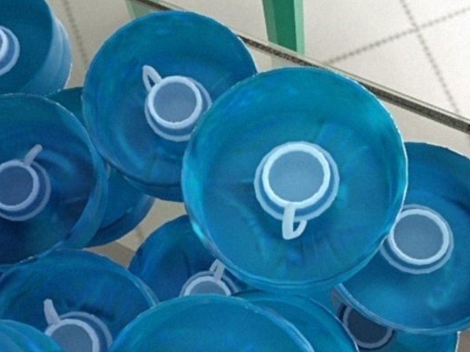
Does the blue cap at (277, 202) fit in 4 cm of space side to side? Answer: No.
